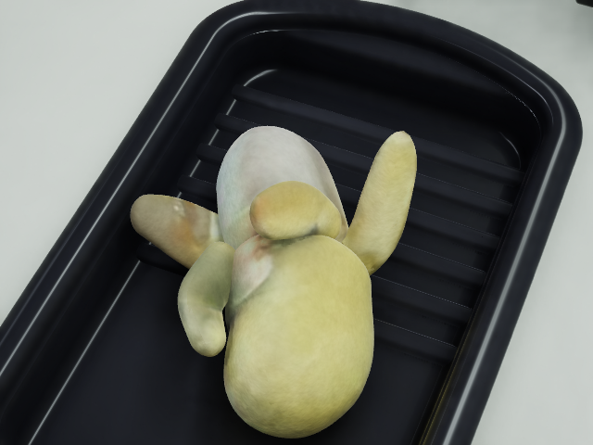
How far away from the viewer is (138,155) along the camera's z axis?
517mm

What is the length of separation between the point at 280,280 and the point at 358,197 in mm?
87

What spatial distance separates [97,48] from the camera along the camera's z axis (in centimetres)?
59.1

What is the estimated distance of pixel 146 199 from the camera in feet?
1.63

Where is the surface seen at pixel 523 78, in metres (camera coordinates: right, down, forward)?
(0.085, -0.054, 0.545)

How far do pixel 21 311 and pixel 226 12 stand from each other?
0.15m

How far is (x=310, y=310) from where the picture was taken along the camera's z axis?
1.499 ft

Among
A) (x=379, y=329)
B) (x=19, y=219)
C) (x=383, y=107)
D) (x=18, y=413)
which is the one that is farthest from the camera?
(x=383, y=107)

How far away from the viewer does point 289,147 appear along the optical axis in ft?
1.65

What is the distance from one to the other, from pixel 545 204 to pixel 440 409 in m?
0.09

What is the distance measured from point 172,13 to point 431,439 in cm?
23.8

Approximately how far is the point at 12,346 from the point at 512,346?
0.17 metres

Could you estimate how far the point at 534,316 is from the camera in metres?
0.51

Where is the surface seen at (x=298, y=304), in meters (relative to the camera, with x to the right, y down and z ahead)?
(0.001, 0.026, 0.457)

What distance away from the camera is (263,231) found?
18.12 inches

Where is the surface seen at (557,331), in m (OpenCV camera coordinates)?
(0.091, 0.038, 0.510)

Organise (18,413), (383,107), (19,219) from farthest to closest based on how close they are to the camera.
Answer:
(383,107) → (19,219) → (18,413)

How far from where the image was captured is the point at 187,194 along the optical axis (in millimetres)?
542

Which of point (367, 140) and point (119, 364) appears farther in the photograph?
point (367, 140)

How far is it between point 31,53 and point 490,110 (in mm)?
185

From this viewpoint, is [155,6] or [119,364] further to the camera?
[155,6]

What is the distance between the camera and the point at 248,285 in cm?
46.7

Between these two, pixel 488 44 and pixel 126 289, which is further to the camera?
pixel 488 44
